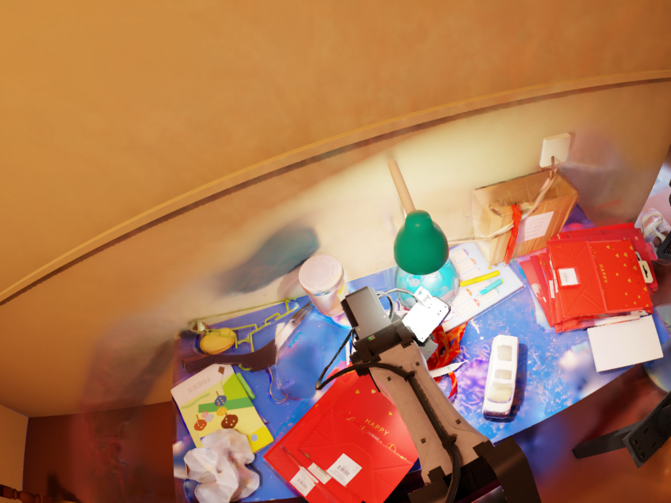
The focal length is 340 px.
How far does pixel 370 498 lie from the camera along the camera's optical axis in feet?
1.588

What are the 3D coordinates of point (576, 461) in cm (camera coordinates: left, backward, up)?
(-80.6, -76.1, -70.3)

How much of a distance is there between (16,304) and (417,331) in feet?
3.544

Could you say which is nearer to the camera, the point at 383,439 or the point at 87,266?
the point at 383,439

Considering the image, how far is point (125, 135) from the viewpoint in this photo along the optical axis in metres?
0.455

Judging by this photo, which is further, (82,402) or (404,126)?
(82,402)

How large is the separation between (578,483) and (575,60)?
1222mm

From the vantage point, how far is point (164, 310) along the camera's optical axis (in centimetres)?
80.8

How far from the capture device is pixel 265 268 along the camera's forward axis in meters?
0.767

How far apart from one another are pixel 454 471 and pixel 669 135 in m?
1.284

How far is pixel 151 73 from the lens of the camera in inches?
15.60

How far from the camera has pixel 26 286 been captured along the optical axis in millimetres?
624

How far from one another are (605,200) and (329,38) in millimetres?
1016

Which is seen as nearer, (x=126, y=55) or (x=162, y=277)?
(x=126, y=55)

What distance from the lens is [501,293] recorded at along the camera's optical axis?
0.720 meters

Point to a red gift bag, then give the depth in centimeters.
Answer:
[608,269], 59.0 centimeters

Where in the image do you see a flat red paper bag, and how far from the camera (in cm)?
[635,241], 60.5 cm

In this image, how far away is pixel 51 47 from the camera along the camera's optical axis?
305 mm

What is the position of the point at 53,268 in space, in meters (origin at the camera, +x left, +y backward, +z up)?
(0.666, -0.594, -0.041)
